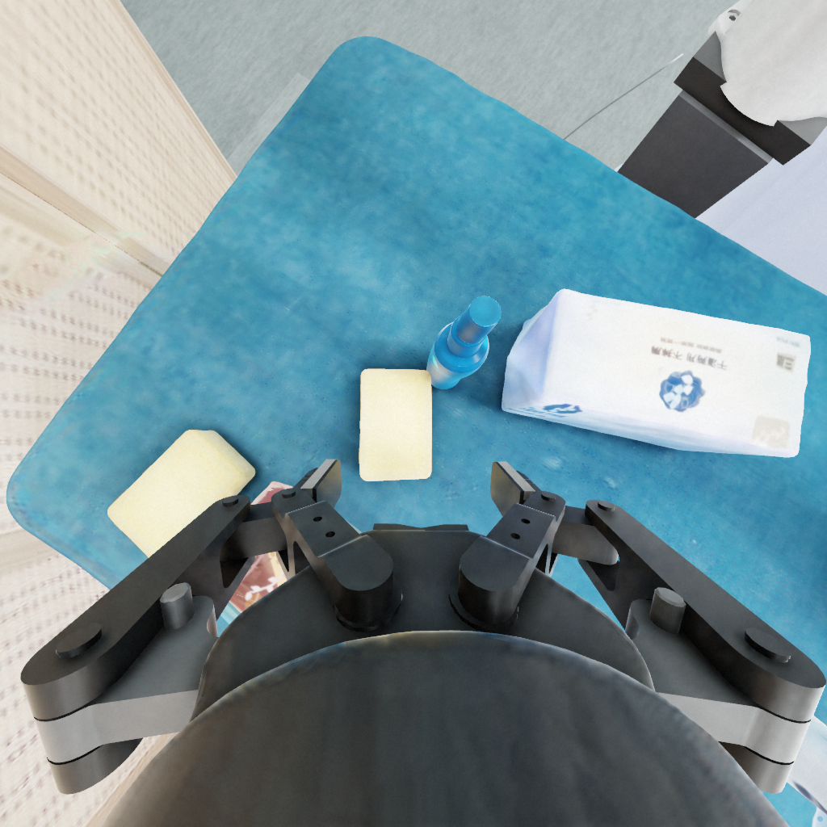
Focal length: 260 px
how far should the hand go to the side and up or down to be in front of the small blue bottle at (455, 359)
Answer:
1.2 inches to the right, 2.6 inches up
What's the left-right, up-down, front-back correction to get the jaws on the spot at (74, 420)?
Answer:
14.4 inches to the left, 0.2 inches up, 5.1 inches forward
Looking at the fingertips, which is closer: the spot at (140, 385) or the yellow sponge at (394, 449)?
Answer:
The yellow sponge at (394, 449)
